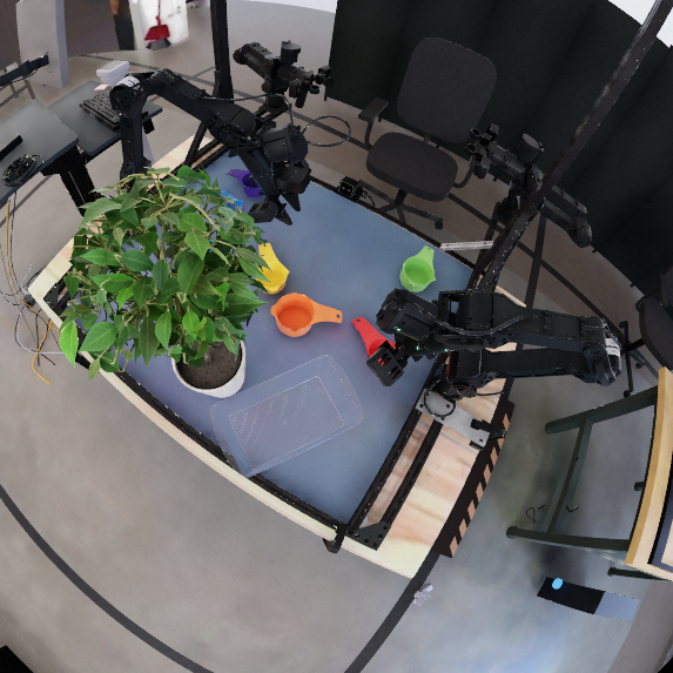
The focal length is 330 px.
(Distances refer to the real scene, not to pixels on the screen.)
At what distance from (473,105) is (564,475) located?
83.31 inches

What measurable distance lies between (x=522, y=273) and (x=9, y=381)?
131.58 inches

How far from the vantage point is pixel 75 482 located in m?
1.166

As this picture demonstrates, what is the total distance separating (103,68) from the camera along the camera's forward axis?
101.1cm

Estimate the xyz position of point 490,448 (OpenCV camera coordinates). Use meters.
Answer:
(0.794, 0.579, 1.528)

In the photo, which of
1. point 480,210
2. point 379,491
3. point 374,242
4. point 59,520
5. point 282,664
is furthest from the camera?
point 480,210

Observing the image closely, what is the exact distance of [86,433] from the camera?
4.160ft

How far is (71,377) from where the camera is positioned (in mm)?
1351

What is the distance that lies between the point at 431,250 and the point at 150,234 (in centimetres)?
70.1

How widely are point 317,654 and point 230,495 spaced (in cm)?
90.9

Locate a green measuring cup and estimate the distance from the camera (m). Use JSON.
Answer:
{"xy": [411, 271], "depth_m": 0.820}

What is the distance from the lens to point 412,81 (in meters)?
1.368

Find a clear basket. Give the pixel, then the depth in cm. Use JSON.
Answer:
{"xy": [255, 435], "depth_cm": 61.8}

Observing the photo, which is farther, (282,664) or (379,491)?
(282,664)

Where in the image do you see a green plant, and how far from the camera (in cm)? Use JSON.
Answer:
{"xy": [214, 280], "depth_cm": 28.0}

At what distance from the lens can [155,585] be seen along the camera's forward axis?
1.063m

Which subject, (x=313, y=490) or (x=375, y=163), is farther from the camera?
(x=375, y=163)

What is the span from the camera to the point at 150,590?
3.436 feet

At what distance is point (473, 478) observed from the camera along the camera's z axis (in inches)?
57.43

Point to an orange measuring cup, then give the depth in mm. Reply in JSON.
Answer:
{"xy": [289, 322], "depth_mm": 723}

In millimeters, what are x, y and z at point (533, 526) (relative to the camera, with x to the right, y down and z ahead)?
(1080, 1045, 1390)
